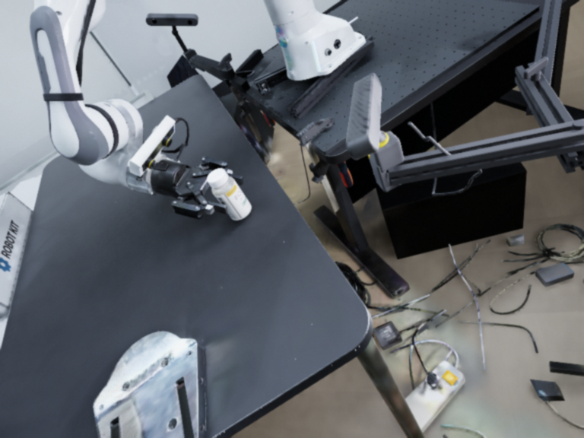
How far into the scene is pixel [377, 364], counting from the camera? Approx. 63.1 cm
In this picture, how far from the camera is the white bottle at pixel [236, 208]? Approx. 76.2 cm
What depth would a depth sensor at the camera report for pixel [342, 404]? Approx. 118.6 cm
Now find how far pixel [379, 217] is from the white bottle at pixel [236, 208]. Approx. 98.8 cm
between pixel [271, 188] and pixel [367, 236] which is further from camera Pixel [367, 236]
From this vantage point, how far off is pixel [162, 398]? Approx. 55.4 cm
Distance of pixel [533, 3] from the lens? Approx. 92.0 cm
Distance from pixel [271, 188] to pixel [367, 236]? Approx. 85.8 cm
